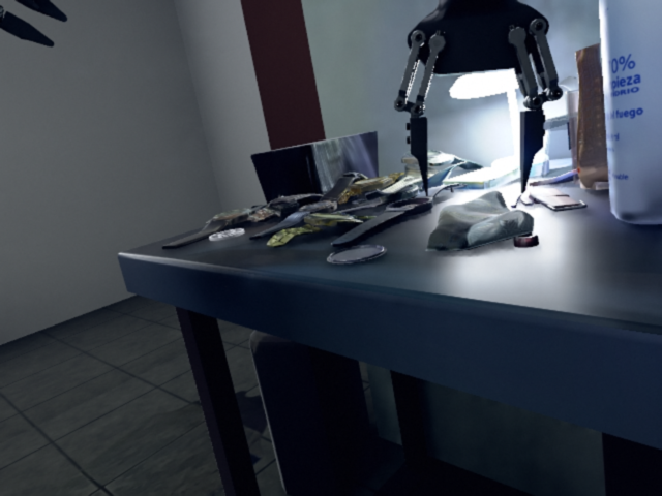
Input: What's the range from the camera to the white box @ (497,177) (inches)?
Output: 21.5 in.
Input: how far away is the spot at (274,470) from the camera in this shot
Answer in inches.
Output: About 41.5 in from the camera.
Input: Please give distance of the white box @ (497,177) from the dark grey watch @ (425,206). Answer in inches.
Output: Looks like 5.0 in.
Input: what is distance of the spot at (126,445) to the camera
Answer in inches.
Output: The spot at (126,445) sits about 49.4 in away.
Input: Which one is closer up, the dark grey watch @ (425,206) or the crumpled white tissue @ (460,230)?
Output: the crumpled white tissue
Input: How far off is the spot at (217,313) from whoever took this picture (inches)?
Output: The depth is 17.0 in.
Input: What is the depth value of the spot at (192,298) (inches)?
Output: Approximately 18.1 in.
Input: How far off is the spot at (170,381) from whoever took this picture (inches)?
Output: The camera is 62.2 in from the spot at (170,381).
